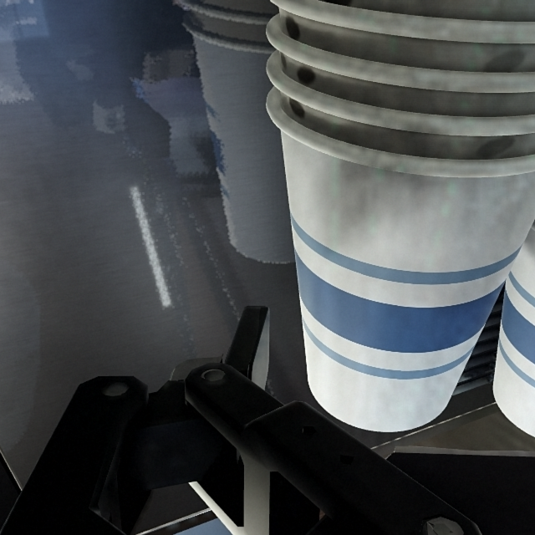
| the point at x=267, y=11 forward distance from tips along the tool axis | 4.5 cm |
| the point at x=155, y=357 up/down from approach axis (gripper frame) | down 4.8 cm |
| the point at x=155, y=357 left/right of gripper | left |
| the point at x=267, y=11 lateral offset from jaws | left 4.5 cm |
| hand lateral shift for the point at x=97, y=129 | left 10.2 cm |
| gripper advance to level with the point at x=97, y=129 | 3.1 cm |
| in-hand camera vertical offset from the gripper axis to the point at x=267, y=11 | up 9.4 cm |
